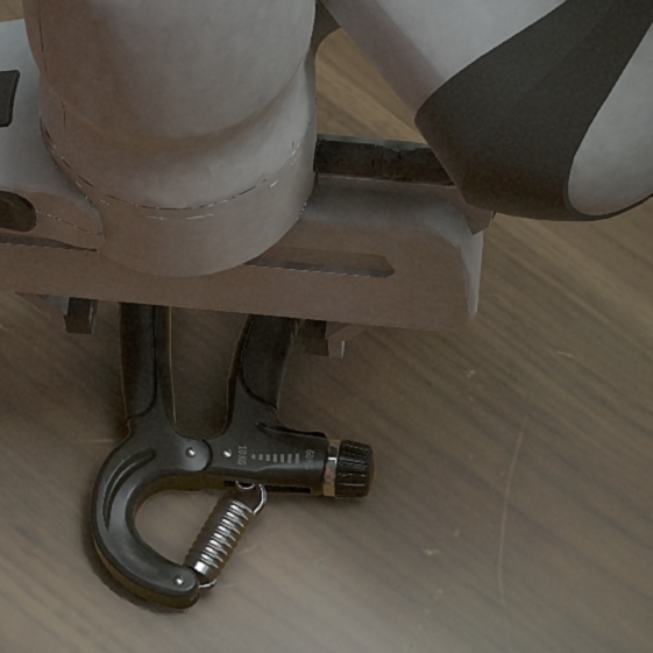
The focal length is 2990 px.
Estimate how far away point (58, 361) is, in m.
1.13
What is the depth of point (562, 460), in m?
1.10
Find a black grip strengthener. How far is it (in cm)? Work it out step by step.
Pixel: (146, 336)
Edge pixels: (111, 451), (374, 476)
Apparent size = √((374 - 111)² + (476 - 451)²) = 264 px
True size ≈ 9.6 cm
Depth = focal length × true size / apparent size = 2990 × 9.6 / 264 = 108.7 cm
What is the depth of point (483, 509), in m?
1.09
